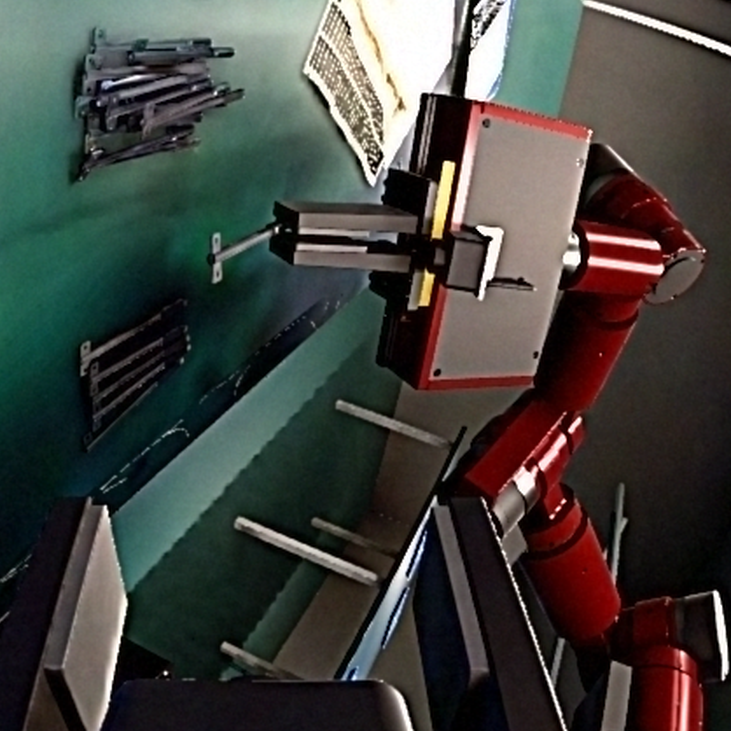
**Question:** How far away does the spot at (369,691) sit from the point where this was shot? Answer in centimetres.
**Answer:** 5.0 centimetres

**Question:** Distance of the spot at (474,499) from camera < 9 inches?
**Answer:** yes

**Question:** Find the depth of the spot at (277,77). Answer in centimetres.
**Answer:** 43.3 centimetres

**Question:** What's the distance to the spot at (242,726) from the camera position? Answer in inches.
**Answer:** 1.7 inches

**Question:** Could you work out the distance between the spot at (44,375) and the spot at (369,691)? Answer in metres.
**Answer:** 0.296 metres

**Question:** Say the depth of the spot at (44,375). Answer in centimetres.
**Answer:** 30.5 centimetres

